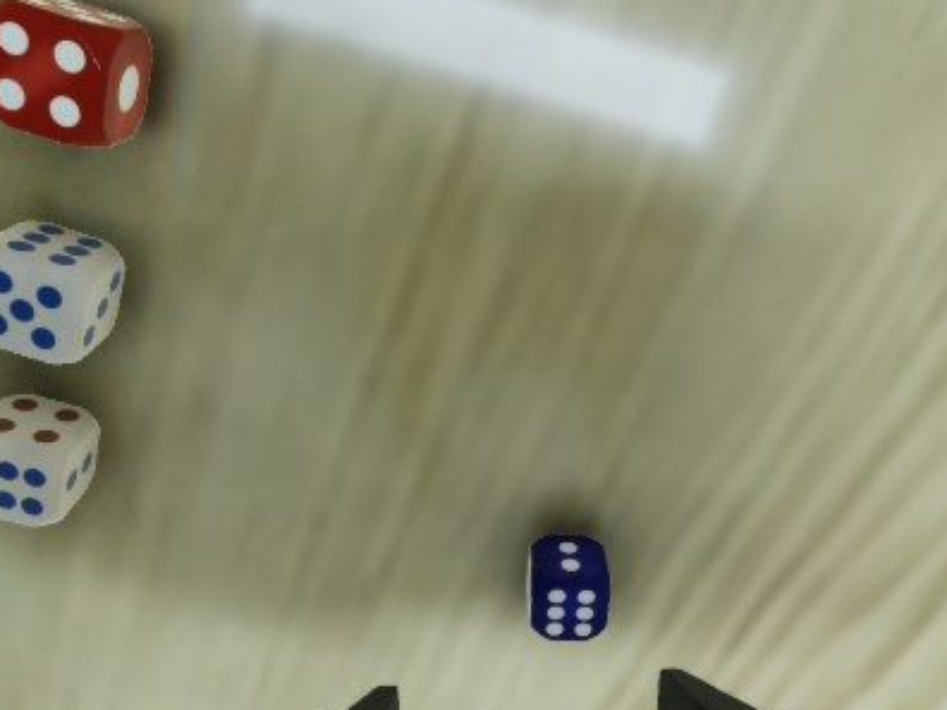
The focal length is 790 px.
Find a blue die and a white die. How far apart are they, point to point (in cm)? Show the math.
Blue die: at (584, 591), depth ≈ 11.9 cm
White die: at (72, 311), depth ≈ 9.9 cm
Gap across the image ≈ 7.8 cm
Depth gap = 11.9 − 9.9 = 2.0 cm
Straight-line distance = √(gap across the image² + depth gap²) = √(7.8² + 2.0²) = 8.1 cm
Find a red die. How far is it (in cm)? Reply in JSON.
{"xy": [68, 44], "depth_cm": 8.5}
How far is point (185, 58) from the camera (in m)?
0.099
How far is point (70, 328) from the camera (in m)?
0.100
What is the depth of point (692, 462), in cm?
12.4
